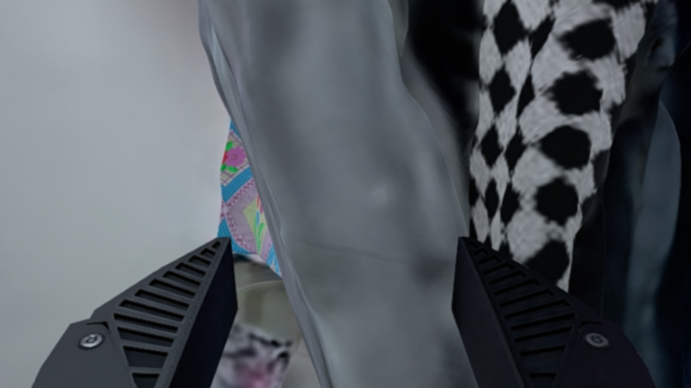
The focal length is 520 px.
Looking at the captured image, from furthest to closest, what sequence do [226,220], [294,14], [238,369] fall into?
1. [226,220]
2. [238,369]
3. [294,14]

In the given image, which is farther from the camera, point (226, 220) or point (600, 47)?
point (226, 220)

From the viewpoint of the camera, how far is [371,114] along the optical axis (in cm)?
14.9

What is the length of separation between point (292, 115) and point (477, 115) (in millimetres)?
79

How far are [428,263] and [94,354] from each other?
0.10m

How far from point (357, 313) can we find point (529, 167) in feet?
0.26

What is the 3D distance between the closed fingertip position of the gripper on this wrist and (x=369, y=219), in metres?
0.02

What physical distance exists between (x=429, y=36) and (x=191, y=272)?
110 millimetres

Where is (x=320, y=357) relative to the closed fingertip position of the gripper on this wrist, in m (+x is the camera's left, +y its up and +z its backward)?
(0.009, -0.042, -0.031)

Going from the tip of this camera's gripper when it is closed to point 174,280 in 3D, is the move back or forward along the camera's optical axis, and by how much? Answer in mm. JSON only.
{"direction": "back", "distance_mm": 32}

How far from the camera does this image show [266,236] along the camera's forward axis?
130.4cm

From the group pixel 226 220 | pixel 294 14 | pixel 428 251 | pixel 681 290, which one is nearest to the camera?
pixel 294 14

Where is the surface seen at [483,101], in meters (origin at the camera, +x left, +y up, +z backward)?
(-0.050, 0.034, -0.189)

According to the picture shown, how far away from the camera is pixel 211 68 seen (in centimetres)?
29.7

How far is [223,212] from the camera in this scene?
1.45 m

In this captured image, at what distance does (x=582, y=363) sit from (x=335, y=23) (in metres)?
0.10

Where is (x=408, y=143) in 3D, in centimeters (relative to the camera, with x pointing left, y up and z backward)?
(-1.9, 1.5, -15.5)

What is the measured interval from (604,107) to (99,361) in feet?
0.55

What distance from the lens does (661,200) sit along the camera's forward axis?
212mm

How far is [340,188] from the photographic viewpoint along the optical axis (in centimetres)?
15.2

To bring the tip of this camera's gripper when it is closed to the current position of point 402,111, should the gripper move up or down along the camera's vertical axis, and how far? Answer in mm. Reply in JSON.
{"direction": "up", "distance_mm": 47}

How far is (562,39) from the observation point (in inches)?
6.69

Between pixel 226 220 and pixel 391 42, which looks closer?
pixel 391 42

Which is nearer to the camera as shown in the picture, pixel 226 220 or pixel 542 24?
pixel 542 24

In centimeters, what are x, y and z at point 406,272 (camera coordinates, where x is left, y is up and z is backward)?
(-1.9, -2.5, -16.4)

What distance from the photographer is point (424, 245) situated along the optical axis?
0.538 feet

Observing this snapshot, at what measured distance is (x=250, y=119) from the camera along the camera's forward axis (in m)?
0.14
